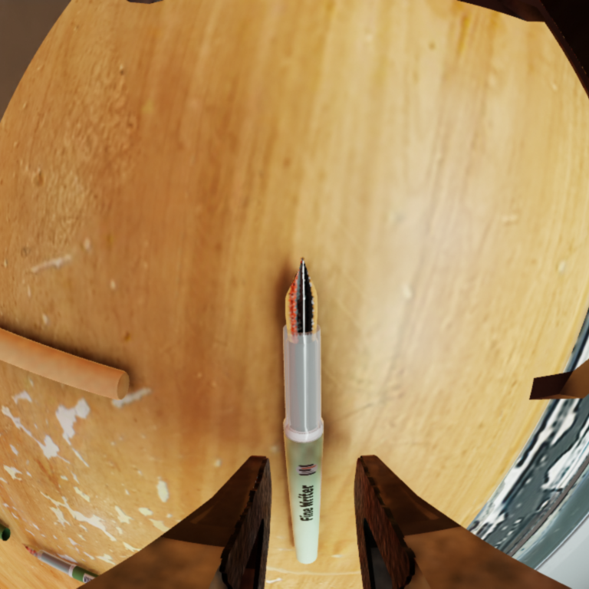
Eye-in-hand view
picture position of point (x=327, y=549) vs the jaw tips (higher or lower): lower
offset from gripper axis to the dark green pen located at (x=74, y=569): 167 mm left, 151 mm down
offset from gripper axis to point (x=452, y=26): 38 mm right, 128 mm up
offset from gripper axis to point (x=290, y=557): 10 mm left, 78 mm down
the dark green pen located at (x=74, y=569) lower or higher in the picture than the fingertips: lower
